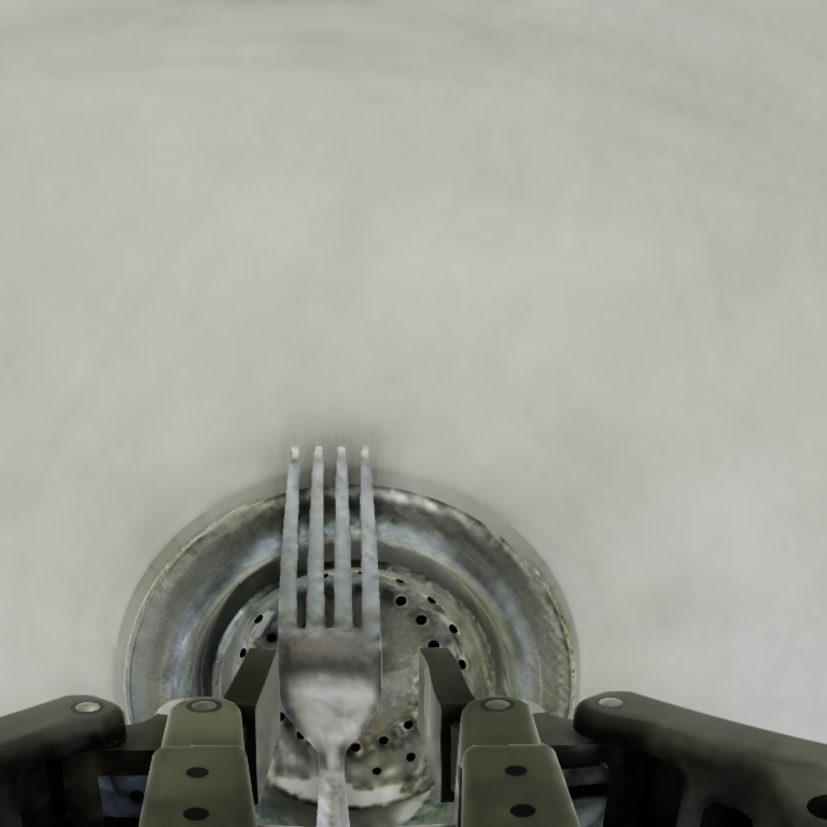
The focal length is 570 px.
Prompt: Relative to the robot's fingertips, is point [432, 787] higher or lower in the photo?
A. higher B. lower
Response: B

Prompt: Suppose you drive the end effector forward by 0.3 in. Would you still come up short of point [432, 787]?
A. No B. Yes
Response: B

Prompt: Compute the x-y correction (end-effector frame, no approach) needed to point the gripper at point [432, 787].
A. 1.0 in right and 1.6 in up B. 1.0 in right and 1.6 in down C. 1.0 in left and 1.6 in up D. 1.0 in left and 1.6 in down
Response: B

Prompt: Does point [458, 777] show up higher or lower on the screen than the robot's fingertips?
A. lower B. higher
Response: A

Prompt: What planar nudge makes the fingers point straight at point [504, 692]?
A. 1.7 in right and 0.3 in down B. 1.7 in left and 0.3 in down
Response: A

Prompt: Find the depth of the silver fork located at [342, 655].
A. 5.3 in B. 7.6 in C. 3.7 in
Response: A

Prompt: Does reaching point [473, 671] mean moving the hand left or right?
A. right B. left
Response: A

